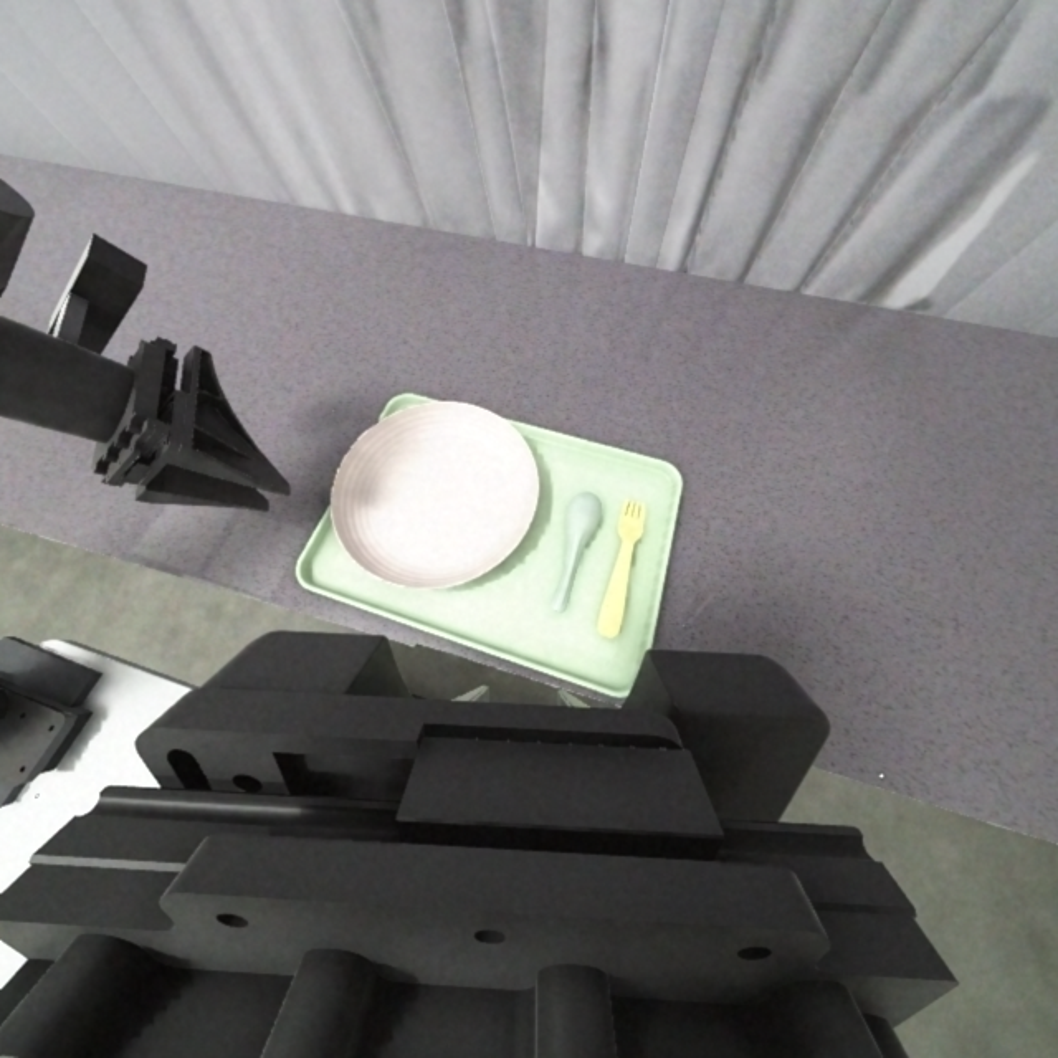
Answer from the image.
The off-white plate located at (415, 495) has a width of 223 mm.
